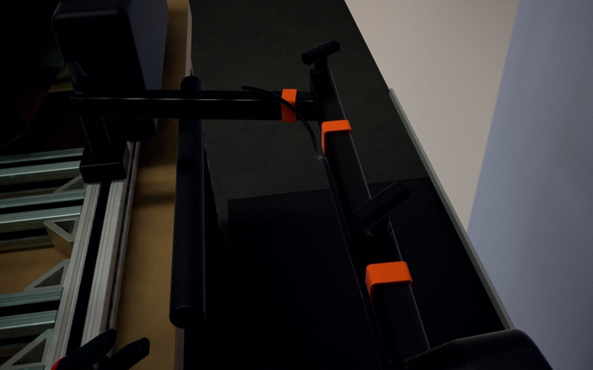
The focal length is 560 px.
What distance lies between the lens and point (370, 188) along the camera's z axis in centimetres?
174.3

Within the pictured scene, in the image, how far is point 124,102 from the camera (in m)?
0.531

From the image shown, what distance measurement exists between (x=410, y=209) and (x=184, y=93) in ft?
4.027

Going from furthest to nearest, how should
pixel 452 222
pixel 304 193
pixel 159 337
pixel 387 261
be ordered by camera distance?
pixel 304 193
pixel 452 222
pixel 159 337
pixel 387 261

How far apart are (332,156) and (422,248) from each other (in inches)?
46.89

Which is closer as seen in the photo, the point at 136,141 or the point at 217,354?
the point at 136,141

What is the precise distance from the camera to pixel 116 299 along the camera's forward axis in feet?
1.648

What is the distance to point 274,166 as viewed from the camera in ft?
6.062

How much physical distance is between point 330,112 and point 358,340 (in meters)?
0.979

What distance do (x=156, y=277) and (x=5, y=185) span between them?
0.714 feet

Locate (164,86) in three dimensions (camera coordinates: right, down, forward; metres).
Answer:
(-0.190, -0.142, 0.806)

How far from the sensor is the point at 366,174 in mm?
1800

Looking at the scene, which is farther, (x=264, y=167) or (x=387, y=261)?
(x=264, y=167)

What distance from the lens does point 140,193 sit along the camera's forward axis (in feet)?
2.059

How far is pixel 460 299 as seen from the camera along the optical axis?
1409 millimetres

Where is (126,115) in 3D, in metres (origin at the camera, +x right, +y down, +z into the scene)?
(-0.163, -0.067, 0.540)

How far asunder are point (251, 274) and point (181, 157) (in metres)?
0.935

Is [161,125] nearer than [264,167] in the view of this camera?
Yes

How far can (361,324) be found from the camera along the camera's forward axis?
4.470 feet

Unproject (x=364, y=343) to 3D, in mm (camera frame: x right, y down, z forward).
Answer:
(161, 373, 1322)

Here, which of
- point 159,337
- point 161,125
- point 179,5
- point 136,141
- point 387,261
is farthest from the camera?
point 179,5

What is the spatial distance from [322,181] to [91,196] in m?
1.246

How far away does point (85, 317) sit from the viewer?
0.459 m
